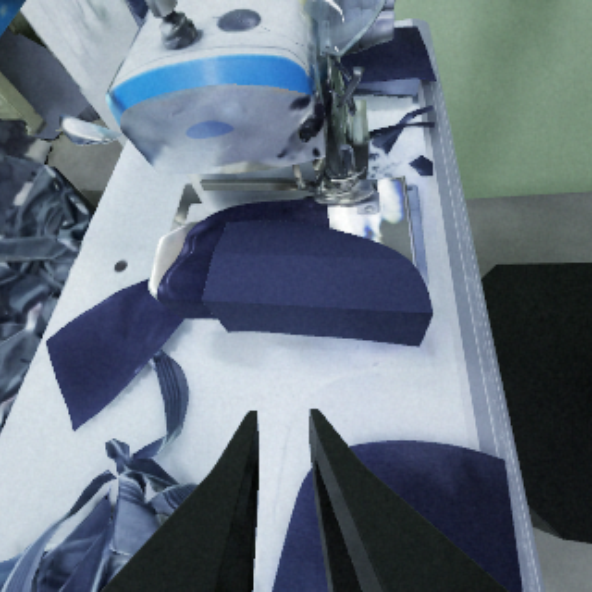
grip width for the dark blue fabric panel at (269,282)	9.5 centimeters
physical length of the dark blue fabric panel at (269,282)	15.9 centimeters
